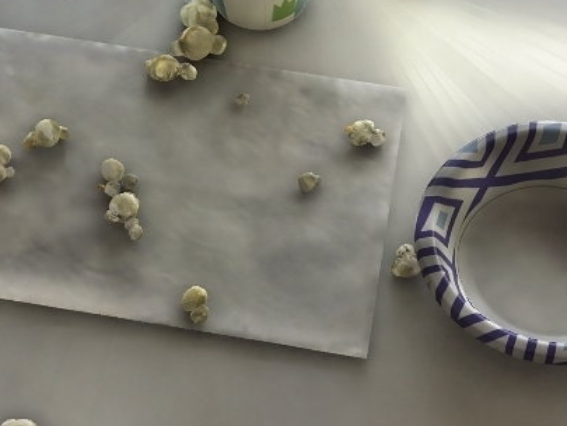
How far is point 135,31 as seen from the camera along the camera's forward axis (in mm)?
1263

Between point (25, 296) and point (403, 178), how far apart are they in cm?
22.2

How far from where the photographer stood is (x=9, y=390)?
114.0cm

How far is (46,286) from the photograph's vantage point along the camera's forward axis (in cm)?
117.0

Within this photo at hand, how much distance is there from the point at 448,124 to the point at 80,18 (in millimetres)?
226

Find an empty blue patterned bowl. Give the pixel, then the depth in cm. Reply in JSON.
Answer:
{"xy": [563, 268], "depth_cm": 118.2}

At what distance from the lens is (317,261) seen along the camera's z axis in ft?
3.876

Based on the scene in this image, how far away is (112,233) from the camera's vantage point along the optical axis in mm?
1189

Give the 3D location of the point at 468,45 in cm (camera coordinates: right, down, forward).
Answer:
(10.8, -9.8, 126.1)

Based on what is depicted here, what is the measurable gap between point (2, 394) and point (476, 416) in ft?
0.823

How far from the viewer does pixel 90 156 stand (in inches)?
47.83

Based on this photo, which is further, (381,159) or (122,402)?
(381,159)

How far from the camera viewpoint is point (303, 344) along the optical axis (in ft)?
3.776

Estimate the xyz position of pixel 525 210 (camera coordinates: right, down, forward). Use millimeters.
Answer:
(135, -1, 1201)

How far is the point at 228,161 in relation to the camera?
1.214m

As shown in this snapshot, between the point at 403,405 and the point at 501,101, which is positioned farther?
the point at 501,101

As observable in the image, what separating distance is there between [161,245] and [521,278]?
19.8 cm

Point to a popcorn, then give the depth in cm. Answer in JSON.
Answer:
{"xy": [192, 48], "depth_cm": 123.7}
